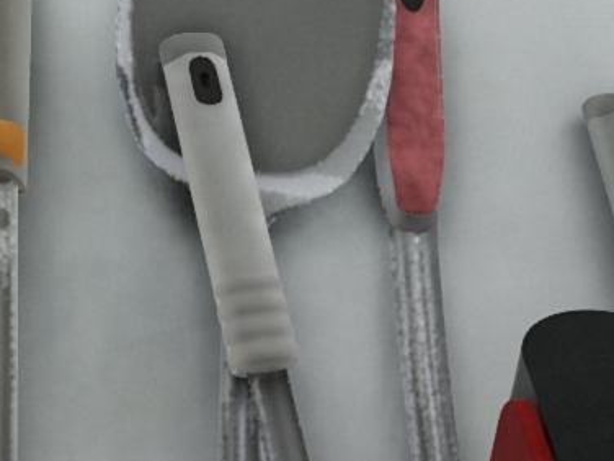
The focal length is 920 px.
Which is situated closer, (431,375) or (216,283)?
(216,283)

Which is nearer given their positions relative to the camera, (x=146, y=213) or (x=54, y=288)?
(x=54, y=288)

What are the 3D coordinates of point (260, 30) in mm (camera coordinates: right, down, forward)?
(-16, -65, 307)

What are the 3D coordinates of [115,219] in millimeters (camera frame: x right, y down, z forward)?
(-59, -3, 278)

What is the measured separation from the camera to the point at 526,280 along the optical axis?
31.5 centimetres

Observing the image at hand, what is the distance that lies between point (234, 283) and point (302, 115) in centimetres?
7.8

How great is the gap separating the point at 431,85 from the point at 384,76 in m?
0.019

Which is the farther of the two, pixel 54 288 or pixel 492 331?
pixel 492 331

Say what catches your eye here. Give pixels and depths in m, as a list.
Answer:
- slotted turner (200, 118): 0.273 m
- solid spatula (413, 218): 0.305 m

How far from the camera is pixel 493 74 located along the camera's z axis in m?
0.351

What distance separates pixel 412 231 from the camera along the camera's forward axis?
0.305m

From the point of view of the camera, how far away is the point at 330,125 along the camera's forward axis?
30.9 centimetres

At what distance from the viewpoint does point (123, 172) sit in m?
0.287

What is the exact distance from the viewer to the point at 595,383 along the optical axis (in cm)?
13.8

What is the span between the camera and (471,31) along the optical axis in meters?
0.358

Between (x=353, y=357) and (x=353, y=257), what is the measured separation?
0.034 m

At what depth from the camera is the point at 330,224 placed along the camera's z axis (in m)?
0.301

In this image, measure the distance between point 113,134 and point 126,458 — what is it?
4.12 inches
